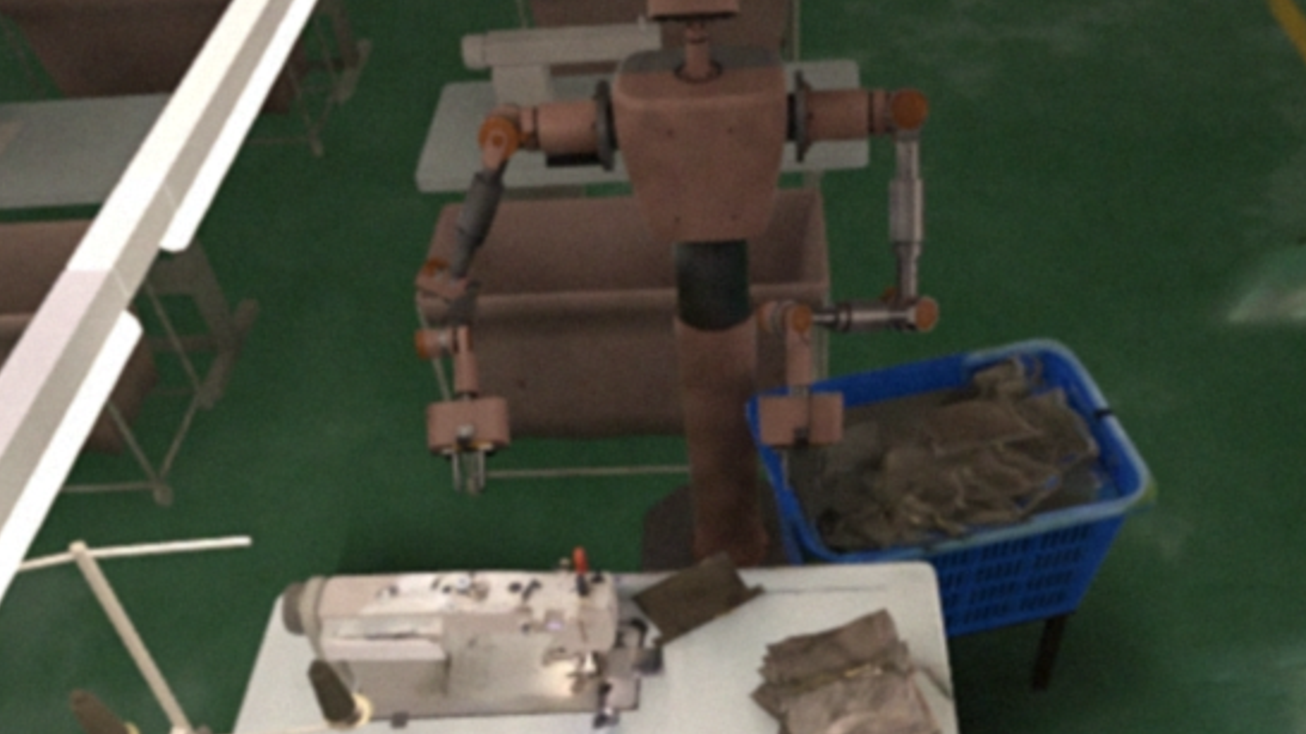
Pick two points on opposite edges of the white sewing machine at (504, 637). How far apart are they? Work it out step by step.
True span ≈ 54.9 cm
Edges: (308, 642), (640, 634)
Span in pixels = √((640 - 308)² + (642 - 634)²) = 332 px
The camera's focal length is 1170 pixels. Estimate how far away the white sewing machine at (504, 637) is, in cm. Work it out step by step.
Distance from the camera = focal length · true span / span in pixels = 1170 · 54.9 / 332 = 193.5 cm
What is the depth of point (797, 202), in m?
3.085
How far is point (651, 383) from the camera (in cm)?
307.0
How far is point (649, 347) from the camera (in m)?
2.970
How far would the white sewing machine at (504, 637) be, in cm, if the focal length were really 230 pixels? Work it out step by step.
Distance from the camera = focal length · true span / span in pixels = 230 · 54.9 / 332 = 38.0 cm
